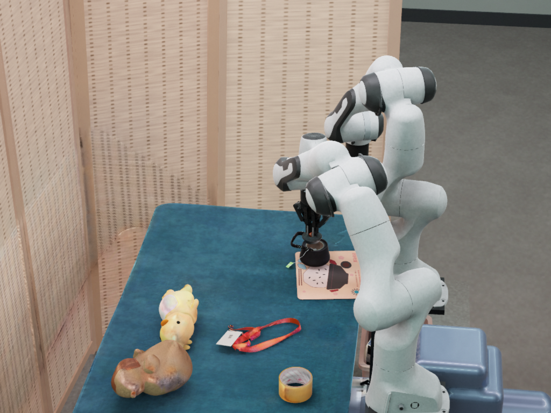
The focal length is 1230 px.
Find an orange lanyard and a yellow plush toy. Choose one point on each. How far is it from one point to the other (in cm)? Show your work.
Orange lanyard: pixel (230, 336), depth ≈ 352.3 cm
Yellow plush toy: pixel (182, 327), depth ≈ 344.8 cm
Difference across the image ≈ 13.7 cm
Depth difference = 352.3 − 344.8 = 7.5 cm
Straight-line distance = √(difference across the image² + depth difference²) = √(13.7² + 7.5²) = 15.6 cm
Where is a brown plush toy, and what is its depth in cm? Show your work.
Location: (152, 366)
Opposite edges: (111, 383), (190, 358)
Apparent size = √((190 − 111)² + (383 − 358)²) = 83 px
Real size ≈ 22.0 cm
Distance from the camera = focal length × real size / apparent size = 1230 × 22.0 / 83 = 326.0 cm
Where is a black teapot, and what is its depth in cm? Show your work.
Location: (310, 258)
Opposite edges: (290, 243), (329, 257)
Apparent size = √((329 − 290)² + (257 − 243)²) = 41 px
Real size ≈ 13.3 cm
Distance from the camera = focal length × real size / apparent size = 1230 × 13.3 / 41 = 399.0 cm
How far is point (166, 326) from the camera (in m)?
3.455
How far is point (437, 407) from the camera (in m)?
3.229
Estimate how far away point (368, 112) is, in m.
3.786
